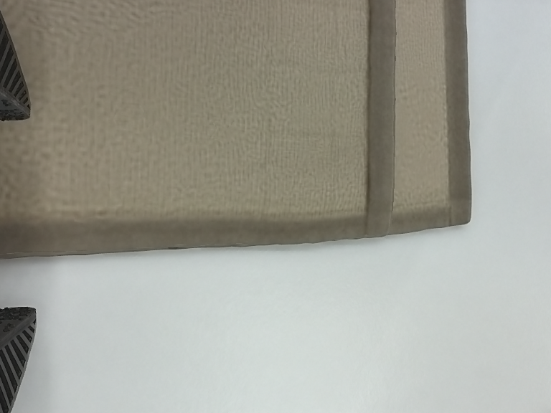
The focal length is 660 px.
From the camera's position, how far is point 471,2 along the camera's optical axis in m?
0.338

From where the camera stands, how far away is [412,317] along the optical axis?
0.310 meters

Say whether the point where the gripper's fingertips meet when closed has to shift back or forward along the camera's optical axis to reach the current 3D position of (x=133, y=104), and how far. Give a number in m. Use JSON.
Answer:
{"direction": "forward", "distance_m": 0.030}

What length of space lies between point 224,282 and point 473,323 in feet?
0.496

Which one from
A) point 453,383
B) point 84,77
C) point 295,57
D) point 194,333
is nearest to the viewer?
point 84,77

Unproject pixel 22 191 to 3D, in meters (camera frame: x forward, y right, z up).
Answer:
(0.206, -0.078, 0.005)

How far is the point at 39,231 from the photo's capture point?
0.686 ft

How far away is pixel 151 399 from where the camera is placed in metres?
0.235

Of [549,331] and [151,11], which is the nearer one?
[151,11]

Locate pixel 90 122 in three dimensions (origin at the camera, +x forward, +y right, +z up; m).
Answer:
(0.218, -0.060, 0.028)

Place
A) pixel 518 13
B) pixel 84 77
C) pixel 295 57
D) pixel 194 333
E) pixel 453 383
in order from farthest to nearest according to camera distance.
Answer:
1. pixel 518 13
2. pixel 453 383
3. pixel 295 57
4. pixel 194 333
5. pixel 84 77

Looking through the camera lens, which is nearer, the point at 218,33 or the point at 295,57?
the point at 218,33

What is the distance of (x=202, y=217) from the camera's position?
0.241 m

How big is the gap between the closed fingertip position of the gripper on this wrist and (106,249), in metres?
0.032

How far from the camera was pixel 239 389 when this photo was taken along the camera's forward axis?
0.837 ft

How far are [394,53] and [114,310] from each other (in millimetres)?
168

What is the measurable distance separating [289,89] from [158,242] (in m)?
0.083

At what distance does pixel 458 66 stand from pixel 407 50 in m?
0.036

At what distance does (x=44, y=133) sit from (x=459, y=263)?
8.33 inches

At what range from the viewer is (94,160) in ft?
0.718

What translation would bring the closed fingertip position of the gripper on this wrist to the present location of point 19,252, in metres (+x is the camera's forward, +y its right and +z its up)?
(0.009, -0.005, -0.012)

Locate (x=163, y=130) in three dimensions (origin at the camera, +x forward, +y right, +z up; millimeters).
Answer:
(233, -39, 27)

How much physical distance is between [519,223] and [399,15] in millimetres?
139

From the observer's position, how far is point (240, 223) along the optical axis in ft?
0.822

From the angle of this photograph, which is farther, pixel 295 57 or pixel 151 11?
pixel 295 57

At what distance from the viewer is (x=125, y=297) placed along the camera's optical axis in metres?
0.229

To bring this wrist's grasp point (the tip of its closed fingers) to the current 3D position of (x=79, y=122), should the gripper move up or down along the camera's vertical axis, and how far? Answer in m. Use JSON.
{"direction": "up", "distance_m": 0.029}
